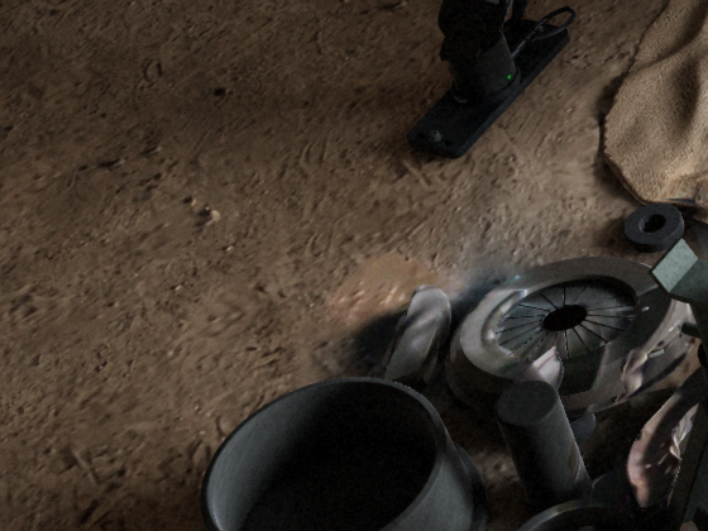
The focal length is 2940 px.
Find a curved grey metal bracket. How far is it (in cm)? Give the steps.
Position in the image: (424, 344)
Edges: (401, 329), (442, 343)
Size in the image = √((442 − 401)² + (343 − 329)²) = 43 px
Physical size ≈ 4.0 cm
Distance from the camera = focal length × physical size ÷ size in the image = 2940 × 4.0 ÷ 43 = 273.5 cm
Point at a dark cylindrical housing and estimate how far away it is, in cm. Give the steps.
Position in the image: (339, 454)
Edges: (201, 491), (486, 491)
Size in the image = 486 − 201 = 285 px
Physical size ≈ 24.8 cm
Distance from the camera = focal length × physical size ÷ size in the image = 2940 × 24.8 ÷ 285 = 255.8 cm
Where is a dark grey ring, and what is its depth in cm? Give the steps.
Position in the image: (653, 210)
Edges: (625, 237), (682, 218)
Size in the image = √((682 − 625)² + (237 − 218)²) = 60 px
Physical size ≈ 5.6 cm
Distance from the camera = focal length × physical size ÷ size in the image = 2940 × 5.6 ÷ 60 = 274.4 cm
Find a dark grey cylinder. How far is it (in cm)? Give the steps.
Position in the image: (532, 440)
Edges: (510, 455), (572, 433)
Size in the image = √((572 − 510)² + (455 − 433)²) = 66 px
Physical size ≈ 5.5 cm
Distance from the camera = focal length × physical size ÷ size in the image = 2940 × 5.5 ÷ 66 = 245.0 cm
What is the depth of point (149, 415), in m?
2.78
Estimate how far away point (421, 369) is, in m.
2.67
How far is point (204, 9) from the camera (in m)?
3.26
